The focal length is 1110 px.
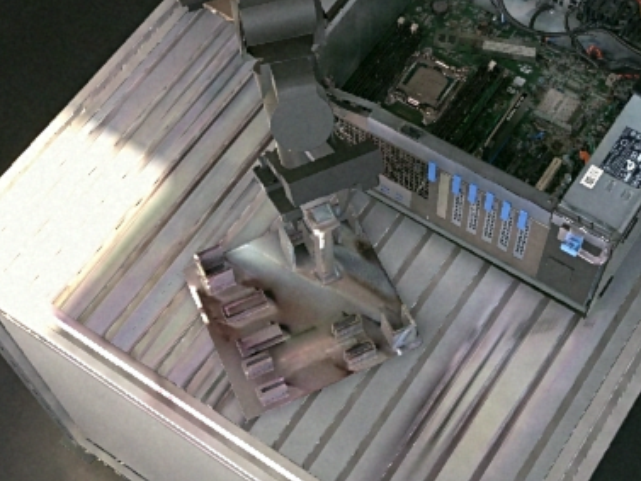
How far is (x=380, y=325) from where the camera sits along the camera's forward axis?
1.280 m

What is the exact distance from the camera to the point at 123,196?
138.2 cm

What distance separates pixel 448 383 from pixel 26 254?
1.765 ft

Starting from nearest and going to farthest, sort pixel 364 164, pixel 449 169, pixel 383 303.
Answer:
pixel 364 164 < pixel 449 169 < pixel 383 303

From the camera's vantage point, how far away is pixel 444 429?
122.2 centimetres

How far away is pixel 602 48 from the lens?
4.720ft

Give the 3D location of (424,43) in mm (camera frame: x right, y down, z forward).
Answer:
(135, -257, 1445)

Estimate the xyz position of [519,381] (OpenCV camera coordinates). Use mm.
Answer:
(224, 159, 1245)

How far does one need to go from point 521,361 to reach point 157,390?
418mm

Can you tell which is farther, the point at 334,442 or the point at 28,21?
the point at 28,21

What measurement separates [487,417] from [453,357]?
0.079 meters

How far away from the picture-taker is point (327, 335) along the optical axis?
4.187ft

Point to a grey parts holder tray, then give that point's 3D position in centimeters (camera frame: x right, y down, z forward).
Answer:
[294, 318], at (-3.0, 9.1, 128.8)

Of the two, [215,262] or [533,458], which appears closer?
[533,458]

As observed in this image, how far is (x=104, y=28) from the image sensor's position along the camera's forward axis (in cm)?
256.1

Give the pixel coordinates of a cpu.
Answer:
[427,84]

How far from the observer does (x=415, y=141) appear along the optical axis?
119.5cm

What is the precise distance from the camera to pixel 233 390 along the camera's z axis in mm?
1249

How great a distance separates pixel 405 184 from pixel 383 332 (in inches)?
6.87
